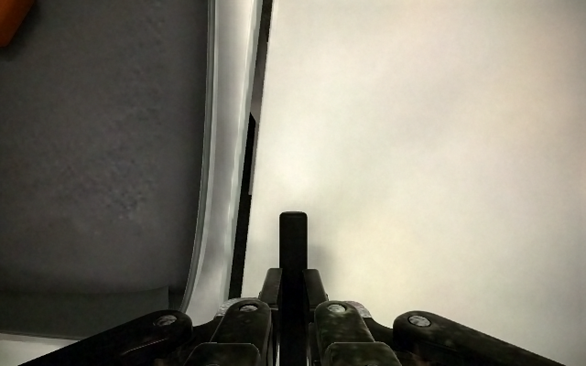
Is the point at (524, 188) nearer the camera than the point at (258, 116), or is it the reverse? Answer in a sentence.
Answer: The point at (524, 188) is closest.
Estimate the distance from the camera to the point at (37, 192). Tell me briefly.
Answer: Roughly 14.2 centimetres from the viewpoint.
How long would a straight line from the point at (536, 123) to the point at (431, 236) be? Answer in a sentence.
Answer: I get 8.1 centimetres.
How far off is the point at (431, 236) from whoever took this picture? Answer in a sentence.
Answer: That's 14.6 centimetres.
